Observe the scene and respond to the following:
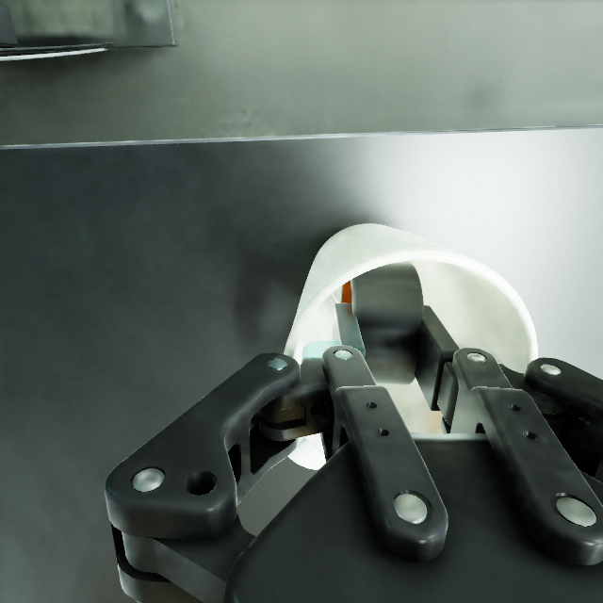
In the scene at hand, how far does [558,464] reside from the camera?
0.271ft

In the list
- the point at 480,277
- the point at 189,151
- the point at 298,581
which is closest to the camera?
the point at 298,581

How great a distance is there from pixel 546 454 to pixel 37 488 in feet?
1.062

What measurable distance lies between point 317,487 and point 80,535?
0.307 meters

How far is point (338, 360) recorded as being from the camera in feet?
0.403

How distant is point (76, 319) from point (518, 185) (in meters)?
0.249

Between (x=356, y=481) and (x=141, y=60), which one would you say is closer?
(x=356, y=481)

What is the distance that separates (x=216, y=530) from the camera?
79 mm

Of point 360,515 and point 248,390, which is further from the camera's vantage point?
point 248,390

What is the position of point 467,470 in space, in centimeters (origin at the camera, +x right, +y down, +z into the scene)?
(3.3, 3.4, 9.0)

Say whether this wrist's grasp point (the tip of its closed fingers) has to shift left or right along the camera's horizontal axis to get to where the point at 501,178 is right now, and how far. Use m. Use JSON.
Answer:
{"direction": "right", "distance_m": 0.071}

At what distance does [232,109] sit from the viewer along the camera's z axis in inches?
35.01

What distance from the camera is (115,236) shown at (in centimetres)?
24.0

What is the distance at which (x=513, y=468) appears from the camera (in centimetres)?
8.2

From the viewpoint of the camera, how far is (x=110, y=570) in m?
0.328

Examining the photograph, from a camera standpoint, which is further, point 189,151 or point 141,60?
point 141,60

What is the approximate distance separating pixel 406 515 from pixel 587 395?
68mm

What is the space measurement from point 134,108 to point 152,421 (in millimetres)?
794

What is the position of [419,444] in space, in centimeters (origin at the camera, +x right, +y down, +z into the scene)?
(2.5, 3.1, 9.7)

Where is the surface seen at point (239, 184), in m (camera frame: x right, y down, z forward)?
(-0.031, -0.060, 0.230)

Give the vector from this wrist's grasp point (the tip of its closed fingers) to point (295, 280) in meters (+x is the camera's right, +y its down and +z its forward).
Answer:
(-0.033, -0.022, 0.076)

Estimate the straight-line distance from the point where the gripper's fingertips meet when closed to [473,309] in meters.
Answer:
0.039

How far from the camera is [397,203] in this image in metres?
0.234

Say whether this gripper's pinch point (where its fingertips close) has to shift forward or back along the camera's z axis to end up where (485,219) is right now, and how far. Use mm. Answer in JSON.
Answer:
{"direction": "forward", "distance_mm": 63}

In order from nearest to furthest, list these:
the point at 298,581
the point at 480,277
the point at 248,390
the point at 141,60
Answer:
the point at 298,581
the point at 248,390
the point at 480,277
the point at 141,60

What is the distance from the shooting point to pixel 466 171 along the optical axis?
228 millimetres
